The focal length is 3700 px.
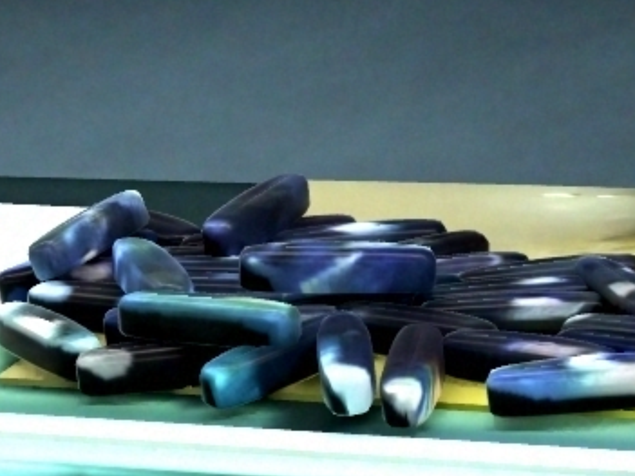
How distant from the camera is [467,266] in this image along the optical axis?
2.055 meters

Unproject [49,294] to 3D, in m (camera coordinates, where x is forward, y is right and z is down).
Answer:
(2.090, -0.151, 0.032)

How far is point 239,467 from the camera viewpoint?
187.2 cm

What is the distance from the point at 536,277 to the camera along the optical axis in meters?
2.015

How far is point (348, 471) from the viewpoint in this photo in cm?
185.1

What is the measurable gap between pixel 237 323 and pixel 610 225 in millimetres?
308

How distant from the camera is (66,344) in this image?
1.998 meters

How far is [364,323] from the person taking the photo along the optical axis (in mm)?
1990

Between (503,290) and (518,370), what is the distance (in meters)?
0.132

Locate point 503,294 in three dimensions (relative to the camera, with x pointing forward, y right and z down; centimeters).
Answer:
(199.3, 10.0, 3.0)

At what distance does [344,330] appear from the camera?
6.366 feet

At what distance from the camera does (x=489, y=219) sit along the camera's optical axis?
2208mm

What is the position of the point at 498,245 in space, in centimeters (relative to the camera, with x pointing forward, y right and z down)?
(215.9, 10.5, 0.4)

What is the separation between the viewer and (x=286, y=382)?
76.93 inches
